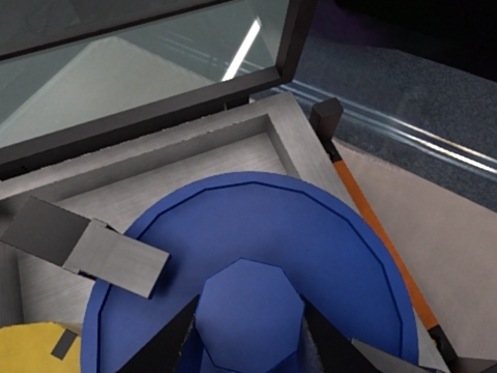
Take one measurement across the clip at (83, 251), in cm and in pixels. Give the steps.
Real span ≈ 1.2 cm
Edge pixels: (74, 273), (97, 219)
Span in pixels = √((97 − 74)² + (273 − 219)²) = 59 px
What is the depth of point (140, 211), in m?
0.209
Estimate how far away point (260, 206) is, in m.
0.082
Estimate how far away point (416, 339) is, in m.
0.068
